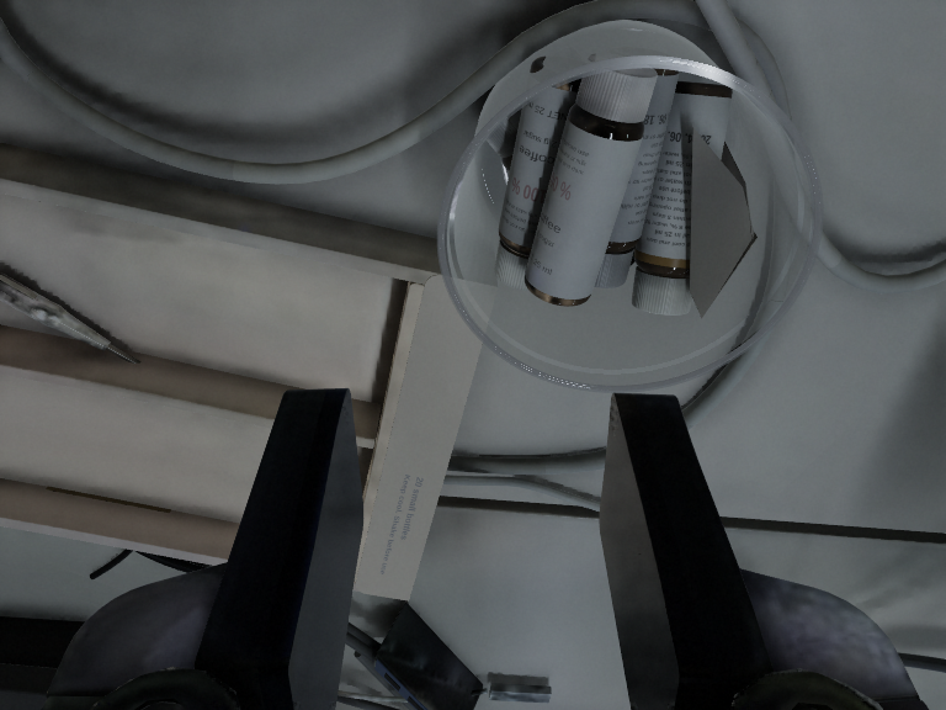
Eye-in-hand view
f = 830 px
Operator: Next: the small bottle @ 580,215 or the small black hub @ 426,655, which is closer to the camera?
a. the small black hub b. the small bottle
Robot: b
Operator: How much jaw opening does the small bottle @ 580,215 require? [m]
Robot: 0.023 meters
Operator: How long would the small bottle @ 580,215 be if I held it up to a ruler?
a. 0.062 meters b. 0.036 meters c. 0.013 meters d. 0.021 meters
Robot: a
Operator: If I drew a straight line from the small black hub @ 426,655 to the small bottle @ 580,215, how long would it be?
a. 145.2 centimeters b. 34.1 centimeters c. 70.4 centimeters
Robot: b
